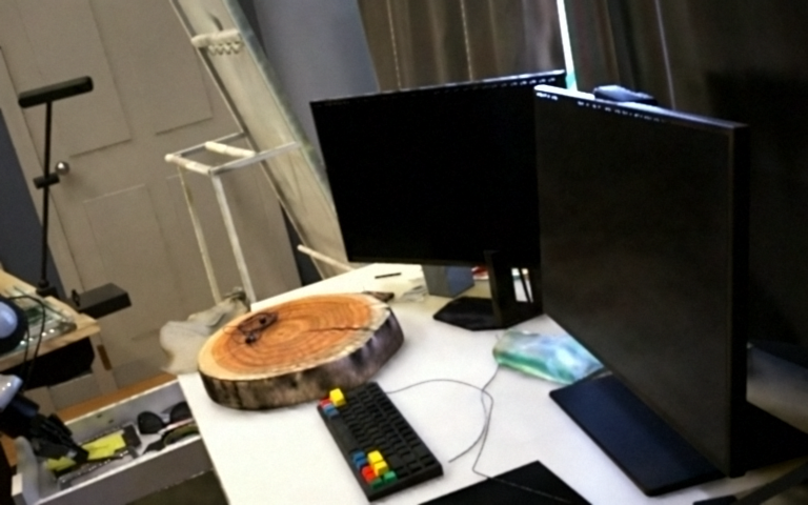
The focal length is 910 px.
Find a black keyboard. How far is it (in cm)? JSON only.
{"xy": [376, 432], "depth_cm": 129.0}
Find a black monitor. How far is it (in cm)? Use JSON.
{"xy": [631, 230], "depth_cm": 104.4}
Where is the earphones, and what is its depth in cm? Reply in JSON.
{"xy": [263, 319], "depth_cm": 166.7}
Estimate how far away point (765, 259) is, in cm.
111.8
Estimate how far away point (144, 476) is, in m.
1.600
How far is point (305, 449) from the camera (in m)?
1.328
